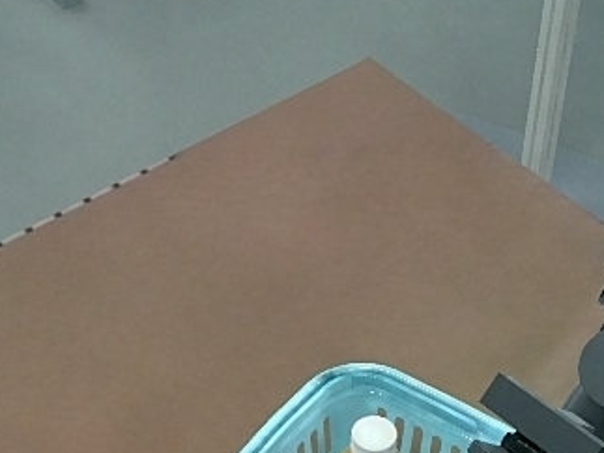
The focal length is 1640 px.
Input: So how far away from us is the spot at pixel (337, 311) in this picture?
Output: 5.7 feet
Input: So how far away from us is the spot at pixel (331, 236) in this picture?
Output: 6.0 feet
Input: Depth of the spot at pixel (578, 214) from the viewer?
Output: 6.1 feet
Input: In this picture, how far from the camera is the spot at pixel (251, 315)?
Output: 5.7 feet
